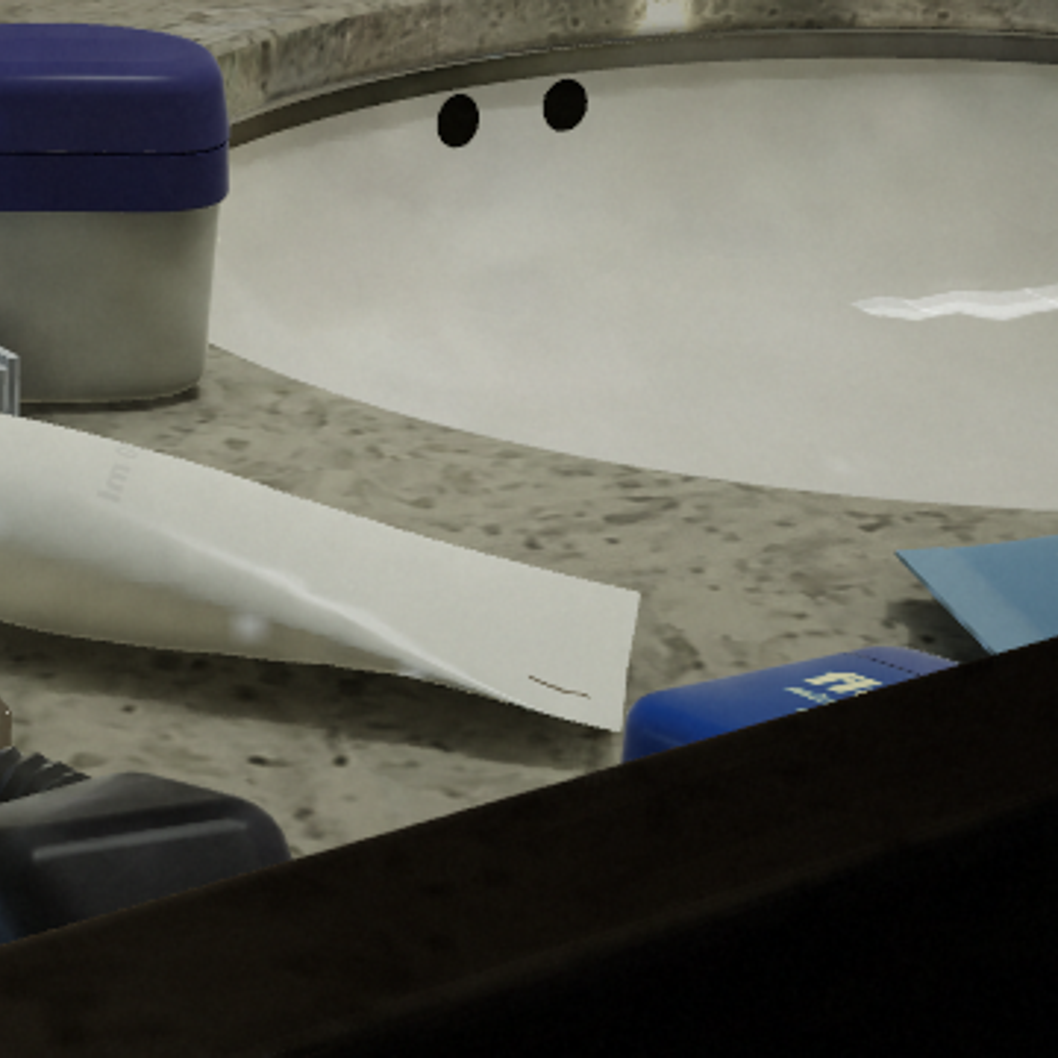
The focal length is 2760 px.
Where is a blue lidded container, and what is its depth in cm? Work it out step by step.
Location: (1, 198)
Edge pixels: (49, 23), (49, 402)
Size in the image = 402 − 23 = 379 px
Real size ≈ 6.1 cm
Distance = focal length × real size / size in the image = 2760 × 6.1 / 379 = 44.4 cm
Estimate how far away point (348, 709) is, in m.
0.360
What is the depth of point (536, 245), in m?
0.757
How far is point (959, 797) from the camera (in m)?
0.180
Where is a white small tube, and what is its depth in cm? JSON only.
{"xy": [177, 545], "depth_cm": 35.6}
